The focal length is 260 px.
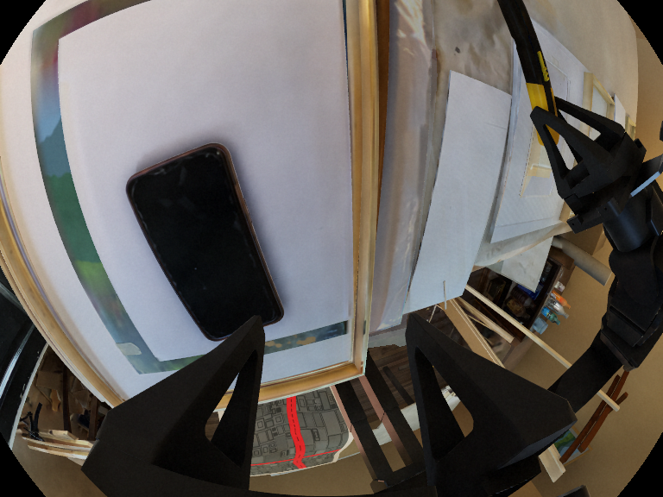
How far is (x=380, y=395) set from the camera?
2.072ft

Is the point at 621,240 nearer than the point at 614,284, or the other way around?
the point at 621,240

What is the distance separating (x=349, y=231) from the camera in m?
0.206

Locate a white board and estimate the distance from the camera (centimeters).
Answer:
(451, 231), 27.3 centimeters

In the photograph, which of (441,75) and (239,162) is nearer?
(239,162)

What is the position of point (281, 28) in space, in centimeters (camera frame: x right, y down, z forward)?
(-3.1, -13.7, 12.0)

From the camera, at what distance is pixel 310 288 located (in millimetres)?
219

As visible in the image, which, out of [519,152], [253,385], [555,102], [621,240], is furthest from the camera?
[519,152]

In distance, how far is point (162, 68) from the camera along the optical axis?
107mm

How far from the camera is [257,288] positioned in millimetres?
191

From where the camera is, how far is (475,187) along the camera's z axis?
0.834ft

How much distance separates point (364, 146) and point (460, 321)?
5.487 ft

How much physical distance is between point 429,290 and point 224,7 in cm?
34.5

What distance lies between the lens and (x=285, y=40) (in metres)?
0.125

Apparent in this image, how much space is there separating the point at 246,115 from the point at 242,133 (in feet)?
0.039

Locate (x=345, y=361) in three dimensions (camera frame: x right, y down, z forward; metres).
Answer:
(0.017, 0.133, 0.288)

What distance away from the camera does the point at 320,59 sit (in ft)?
0.451

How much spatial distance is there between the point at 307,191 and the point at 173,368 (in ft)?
0.716

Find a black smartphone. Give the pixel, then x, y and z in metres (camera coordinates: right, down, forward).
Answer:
[202, 213], at (-0.082, -0.022, 0.152)
